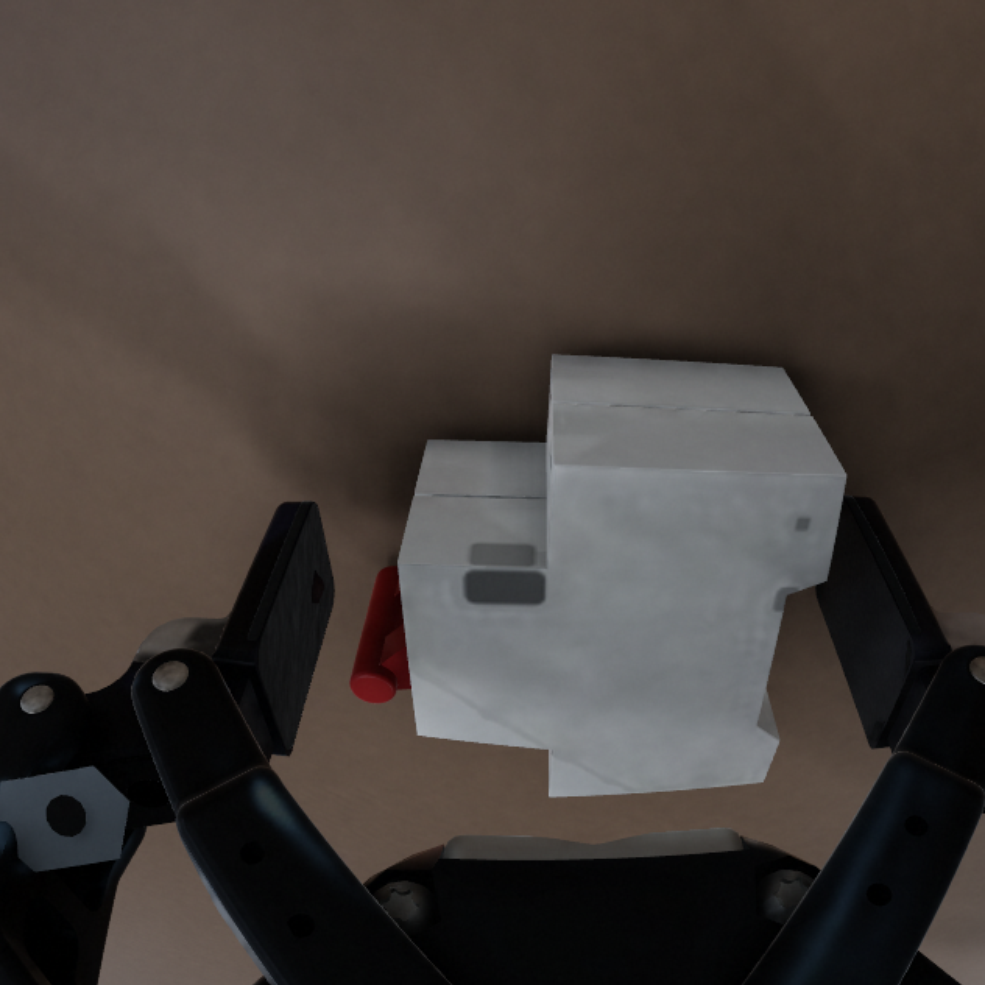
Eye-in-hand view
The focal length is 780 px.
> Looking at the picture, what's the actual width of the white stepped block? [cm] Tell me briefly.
About 6.1 centimeters across.
